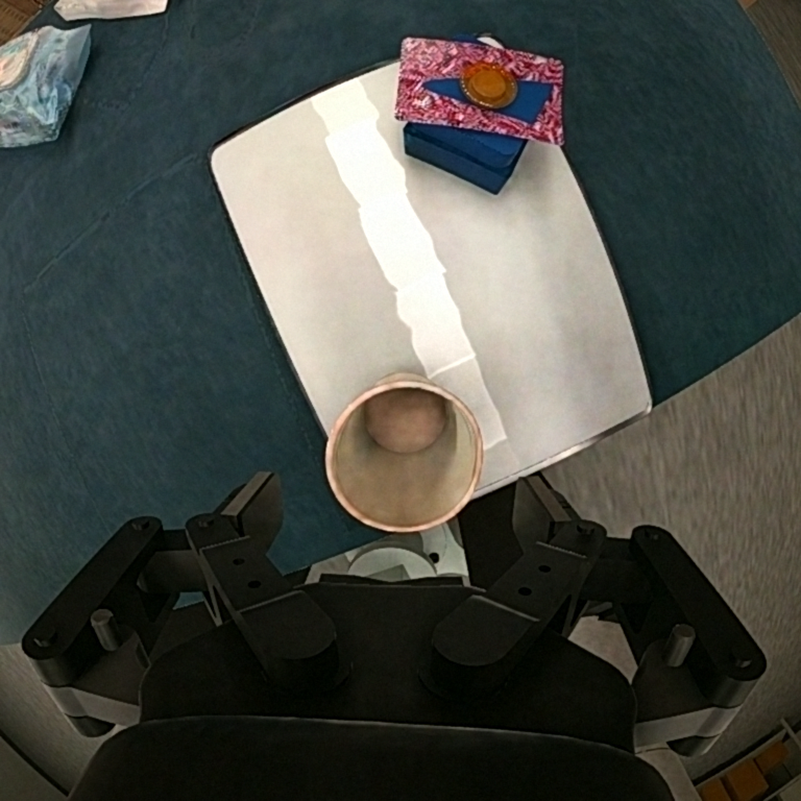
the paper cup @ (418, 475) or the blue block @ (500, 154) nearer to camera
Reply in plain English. The blue block sits closer.
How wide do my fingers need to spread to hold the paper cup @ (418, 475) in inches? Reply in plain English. Just about 2.9 inches.
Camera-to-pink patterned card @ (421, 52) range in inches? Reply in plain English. 6.4 inches.
